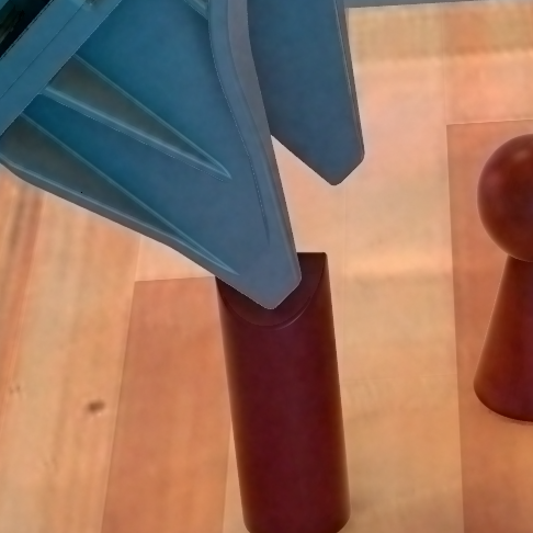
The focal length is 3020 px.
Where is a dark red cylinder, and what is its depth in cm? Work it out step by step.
Pixel: (286, 441)
Opposite edges: (230, 406), (340, 394)
Size in the image = √((340 − 230)² + (406 − 394)²) = 111 px
Actual size ≈ 2.7 cm
Depth = focal length × actual size / size in the image = 3020 × 2.7 / 111 = 73.5 cm
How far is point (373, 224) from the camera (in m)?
0.881
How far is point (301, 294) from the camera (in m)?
0.711
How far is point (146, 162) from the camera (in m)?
0.678
